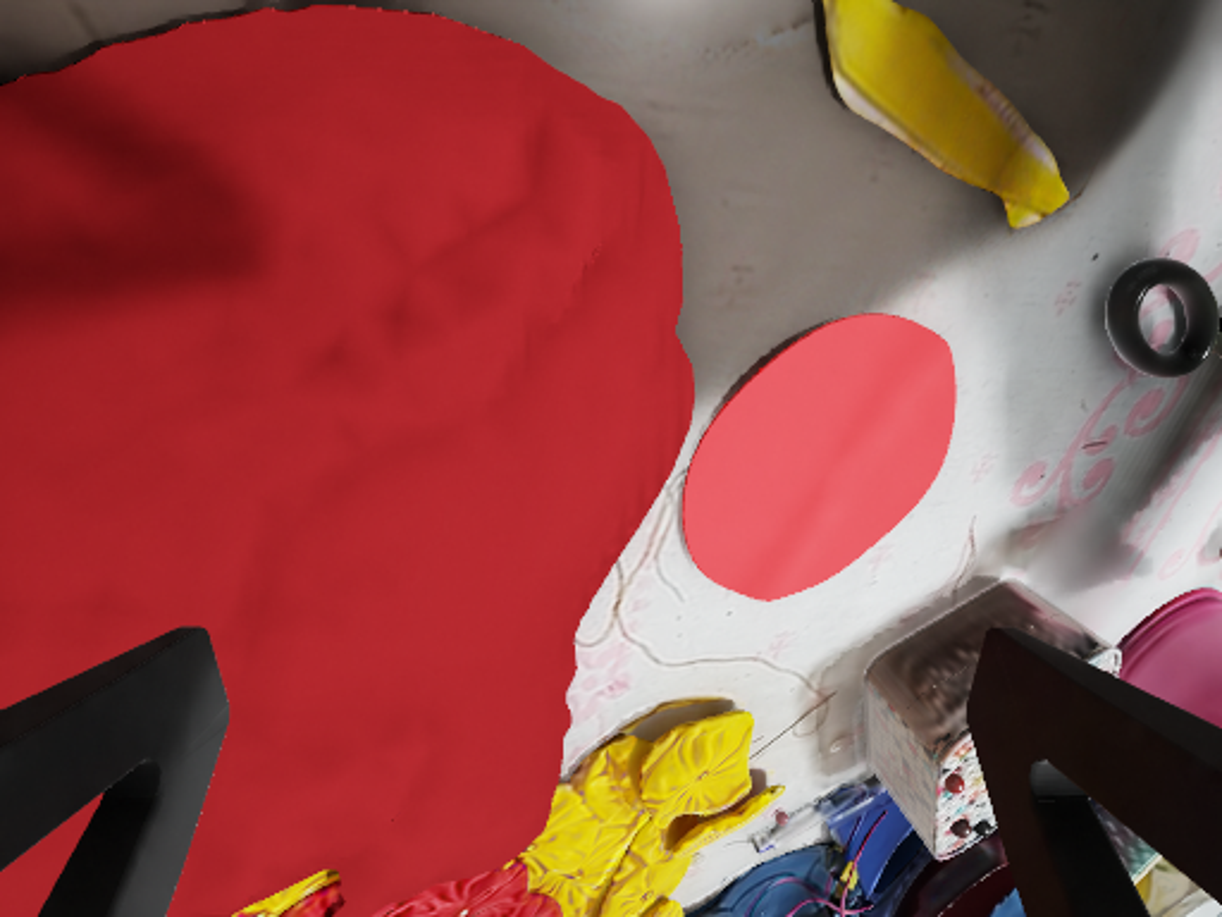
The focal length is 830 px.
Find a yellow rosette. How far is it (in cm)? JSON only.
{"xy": [743, 817], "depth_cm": 31.0}
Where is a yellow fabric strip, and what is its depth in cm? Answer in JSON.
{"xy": [1001, 156], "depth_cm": 21.6}
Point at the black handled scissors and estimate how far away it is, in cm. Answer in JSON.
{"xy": [1125, 318], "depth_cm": 26.1}
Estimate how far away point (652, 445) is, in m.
0.205
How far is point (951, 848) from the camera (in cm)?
34.6
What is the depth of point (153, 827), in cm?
8.4
